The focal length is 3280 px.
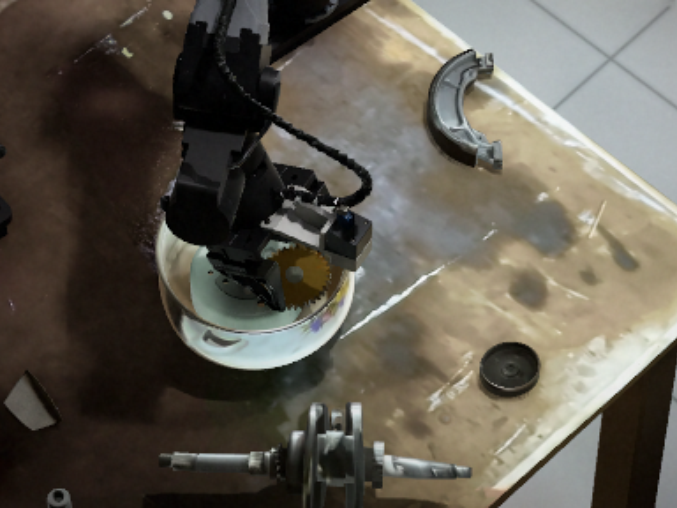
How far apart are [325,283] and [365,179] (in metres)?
0.201

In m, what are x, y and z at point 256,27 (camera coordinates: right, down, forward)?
(-0.068, -0.189, 2.732)

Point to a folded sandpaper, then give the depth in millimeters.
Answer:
[41, 410], 2929 millimeters

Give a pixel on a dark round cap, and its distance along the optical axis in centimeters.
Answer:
[506,358], 294.9 centimeters

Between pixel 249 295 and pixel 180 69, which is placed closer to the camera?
pixel 180 69

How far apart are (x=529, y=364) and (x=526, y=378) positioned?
0.015 metres

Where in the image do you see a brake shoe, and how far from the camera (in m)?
(457,80), 3.104 m

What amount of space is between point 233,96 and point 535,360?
407 mm

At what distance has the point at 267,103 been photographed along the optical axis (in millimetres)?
2751

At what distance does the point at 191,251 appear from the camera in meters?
3.007

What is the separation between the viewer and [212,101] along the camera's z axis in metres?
2.744

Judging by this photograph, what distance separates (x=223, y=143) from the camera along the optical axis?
9.047ft

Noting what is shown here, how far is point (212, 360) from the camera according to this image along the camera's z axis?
9.602 feet

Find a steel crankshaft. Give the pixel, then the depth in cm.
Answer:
(312, 461), 280.2 cm

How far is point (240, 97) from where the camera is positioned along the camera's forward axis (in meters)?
2.660

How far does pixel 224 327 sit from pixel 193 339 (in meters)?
0.050

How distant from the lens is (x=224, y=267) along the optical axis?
113.04 inches

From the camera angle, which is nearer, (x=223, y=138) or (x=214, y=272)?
(x=223, y=138)

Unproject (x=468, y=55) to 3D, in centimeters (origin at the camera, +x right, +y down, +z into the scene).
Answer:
(12.3, -18.8, 310.7)

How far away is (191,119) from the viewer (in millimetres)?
2776

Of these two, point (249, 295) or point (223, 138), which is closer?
point (223, 138)
